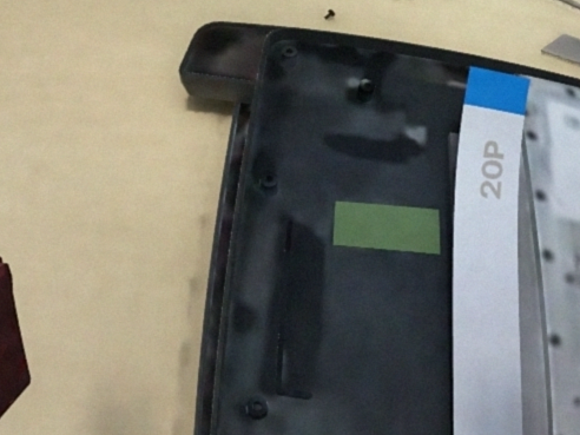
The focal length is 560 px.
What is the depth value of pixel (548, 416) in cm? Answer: Close to 13.4 centimetres.
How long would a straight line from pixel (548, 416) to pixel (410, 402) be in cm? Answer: Approximately 4.0 centimetres.
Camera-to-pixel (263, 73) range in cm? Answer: Around 18.2 centimetres.
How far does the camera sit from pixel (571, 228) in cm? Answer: 15.9 centimetres or so.
